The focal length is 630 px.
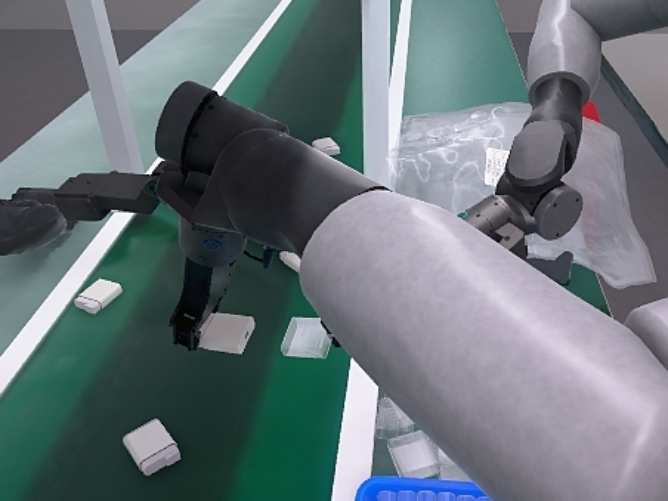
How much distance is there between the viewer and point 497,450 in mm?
224

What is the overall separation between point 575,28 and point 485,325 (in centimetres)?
64.7

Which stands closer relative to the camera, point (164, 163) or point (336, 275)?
point (336, 275)

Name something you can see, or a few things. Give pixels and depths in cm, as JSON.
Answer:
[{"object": "clear case", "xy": [296, 337], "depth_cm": 62.7}, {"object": "white component", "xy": [150, 463], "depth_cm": 66.4}]

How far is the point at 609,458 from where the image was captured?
196 mm

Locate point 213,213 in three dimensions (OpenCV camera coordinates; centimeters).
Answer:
(-7.5, -2.3, 40.0)

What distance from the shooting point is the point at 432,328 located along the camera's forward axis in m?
0.248

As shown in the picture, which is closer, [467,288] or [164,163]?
[467,288]

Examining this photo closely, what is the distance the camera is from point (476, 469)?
23.6 cm

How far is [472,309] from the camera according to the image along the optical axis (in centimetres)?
24.4

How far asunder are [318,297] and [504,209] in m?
0.383

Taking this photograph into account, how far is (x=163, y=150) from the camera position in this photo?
445 mm

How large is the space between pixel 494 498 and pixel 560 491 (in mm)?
37

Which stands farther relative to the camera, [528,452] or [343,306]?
[343,306]

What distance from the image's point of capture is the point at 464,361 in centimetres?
23.7

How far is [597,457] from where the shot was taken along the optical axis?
0.198 meters

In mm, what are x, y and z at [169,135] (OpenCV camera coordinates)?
(-112, -79, 436)

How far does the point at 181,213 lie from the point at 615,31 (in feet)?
1.977
